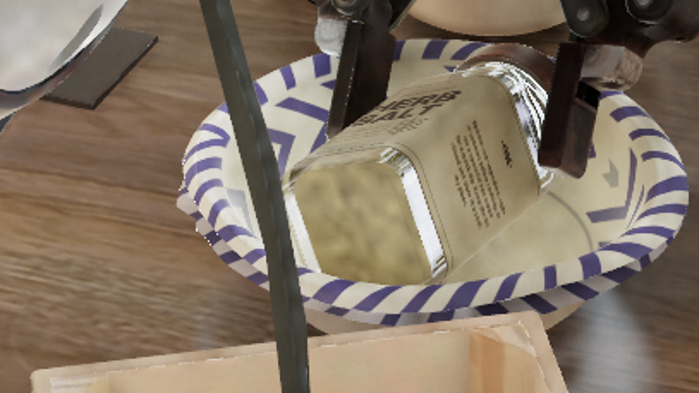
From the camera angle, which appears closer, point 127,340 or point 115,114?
point 127,340

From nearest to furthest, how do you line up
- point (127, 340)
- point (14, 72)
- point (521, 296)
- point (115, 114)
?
point (14, 72)
point (521, 296)
point (127, 340)
point (115, 114)

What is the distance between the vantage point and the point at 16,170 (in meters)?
0.894

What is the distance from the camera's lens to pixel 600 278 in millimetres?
777

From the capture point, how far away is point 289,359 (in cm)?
49.4

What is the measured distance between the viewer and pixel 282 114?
2.824ft

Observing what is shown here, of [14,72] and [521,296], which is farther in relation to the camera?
[521,296]

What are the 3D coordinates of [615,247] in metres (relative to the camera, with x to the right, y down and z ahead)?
(0.076, 0.015, 0.781)

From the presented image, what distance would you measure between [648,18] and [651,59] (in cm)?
16.1

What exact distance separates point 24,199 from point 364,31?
0.128m

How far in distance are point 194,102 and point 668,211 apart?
0.197 metres

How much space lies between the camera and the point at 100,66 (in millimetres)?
943

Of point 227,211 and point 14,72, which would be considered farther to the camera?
point 227,211

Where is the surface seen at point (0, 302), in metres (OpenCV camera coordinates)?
(-0.106, 0.032, 0.833)

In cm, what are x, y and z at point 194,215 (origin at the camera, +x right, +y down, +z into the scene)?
(-4.6, 0.6, 80.9)

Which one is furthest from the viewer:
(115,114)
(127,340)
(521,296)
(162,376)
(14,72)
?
(115,114)

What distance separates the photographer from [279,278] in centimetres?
48.7

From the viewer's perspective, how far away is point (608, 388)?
2.604ft

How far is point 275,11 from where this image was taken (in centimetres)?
97.7

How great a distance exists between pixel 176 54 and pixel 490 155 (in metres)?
0.186

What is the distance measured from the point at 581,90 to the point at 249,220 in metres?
0.108

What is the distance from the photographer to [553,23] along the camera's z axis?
957 millimetres
